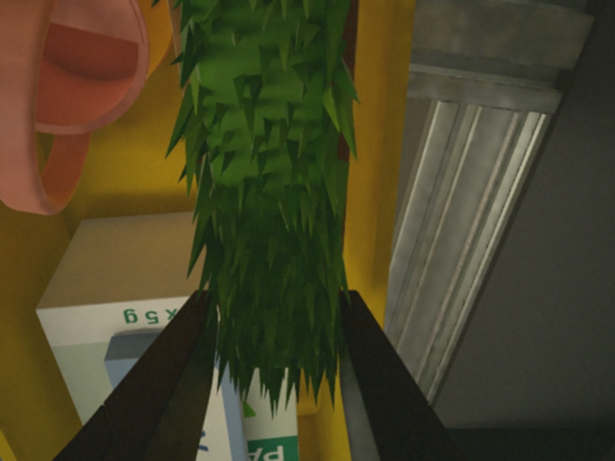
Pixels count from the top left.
Now find how far the spot at [222, 281] is from the toy turf located at [279, 307]. Answer in millimeters.
13 mm
Between the spot at [467, 383] and the spot at [240, 137], which is further from where the shot was taken?
the spot at [467, 383]
Which has the larger distance to the camera, the toy turf located at [279, 307] or the spot at [553, 445]?
the spot at [553, 445]
please estimate depth for the spot at [172, 328]
Answer in millimeters.
100 mm
Compute the depth of the spot at [164, 418] in camera coordinates. Answer in millimeters.
83 mm
The spot at [222, 281] is how far from the camera? Answer in millimeters.
102 mm
